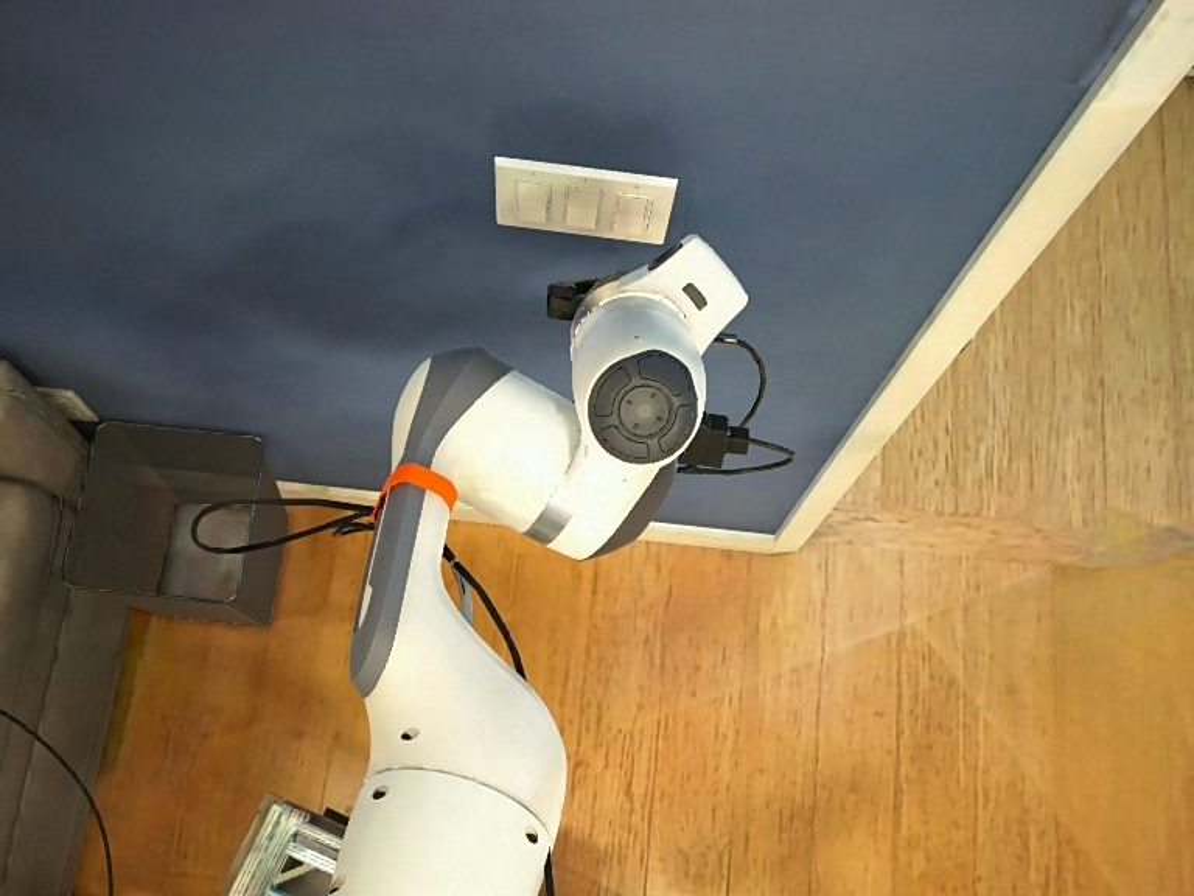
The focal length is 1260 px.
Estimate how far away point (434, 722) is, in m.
0.675
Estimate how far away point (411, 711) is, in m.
0.683
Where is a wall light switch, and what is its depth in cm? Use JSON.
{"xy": [659, 217], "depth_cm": 116.8}
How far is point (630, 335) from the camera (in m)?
0.784
